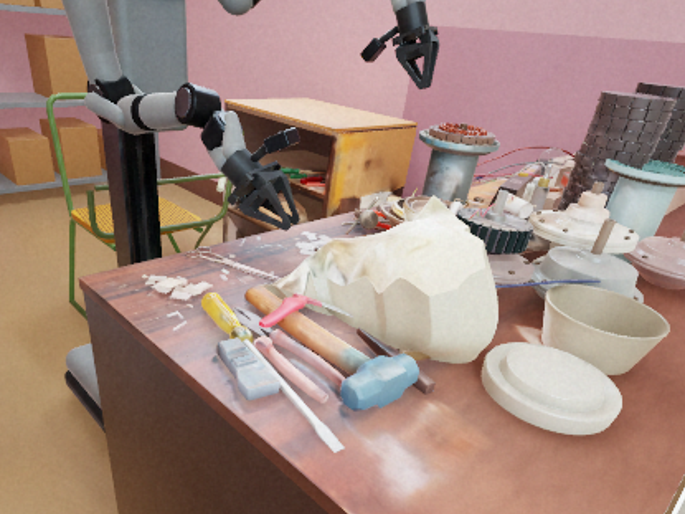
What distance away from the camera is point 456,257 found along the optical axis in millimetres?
597

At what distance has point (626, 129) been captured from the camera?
1.04 metres

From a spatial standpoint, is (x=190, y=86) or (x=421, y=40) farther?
(x=421, y=40)

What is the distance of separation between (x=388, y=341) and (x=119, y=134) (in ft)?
3.15

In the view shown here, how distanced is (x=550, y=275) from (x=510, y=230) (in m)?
0.11

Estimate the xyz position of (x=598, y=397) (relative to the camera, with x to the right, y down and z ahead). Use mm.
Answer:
(271, 157, 540)

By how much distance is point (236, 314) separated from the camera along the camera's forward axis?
63.0 cm

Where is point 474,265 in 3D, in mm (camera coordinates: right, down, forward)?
(148, 17, 588)

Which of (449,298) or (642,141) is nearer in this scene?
(449,298)

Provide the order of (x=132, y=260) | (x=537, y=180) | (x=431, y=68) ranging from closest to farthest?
(x=431, y=68) < (x=537, y=180) < (x=132, y=260)

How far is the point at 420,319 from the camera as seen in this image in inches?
22.42

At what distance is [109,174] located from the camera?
1.31 metres

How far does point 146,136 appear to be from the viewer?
4.214ft

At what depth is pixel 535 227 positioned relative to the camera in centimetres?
90.1

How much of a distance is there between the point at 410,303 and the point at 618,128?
2.294 ft

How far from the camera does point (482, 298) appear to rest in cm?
57.7

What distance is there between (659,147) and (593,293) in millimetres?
555
